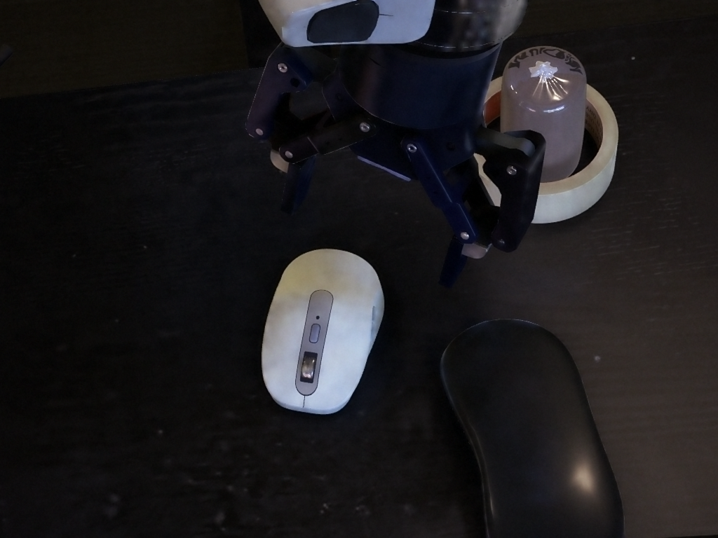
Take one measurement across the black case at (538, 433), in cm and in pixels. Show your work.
Real span ≈ 7.4 cm
Endpoints: (467, 456), (593, 417)
Span in pixels = √((593 - 467)² + (456 - 417)²) = 132 px
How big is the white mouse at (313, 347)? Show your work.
Real span ≈ 9.9 cm
Endpoints: (293, 410), (346, 251)
Span in pixels = √((346 - 293)² + (410 - 251)²) = 168 px
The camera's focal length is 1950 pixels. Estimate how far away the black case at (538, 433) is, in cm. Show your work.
Distance from the camera = focal length · real span / span in pixels = 1950 · 7.4 / 132 = 109.3 cm
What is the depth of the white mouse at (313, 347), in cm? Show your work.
Distance from the camera = focal length · real span / span in pixels = 1950 · 9.9 / 168 = 114.9 cm
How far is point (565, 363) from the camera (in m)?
1.05
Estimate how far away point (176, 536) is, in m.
1.05
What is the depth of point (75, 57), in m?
2.17
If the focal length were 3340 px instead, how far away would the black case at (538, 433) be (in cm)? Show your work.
Distance from the camera = focal length · real span / span in pixels = 3340 · 7.4 / 132 = 187.2 cm
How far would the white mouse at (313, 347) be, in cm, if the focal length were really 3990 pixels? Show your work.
Distance from the camera = focal length · real span / span in pixels = 3990 · 9.9 / 168 = 235.1 cm
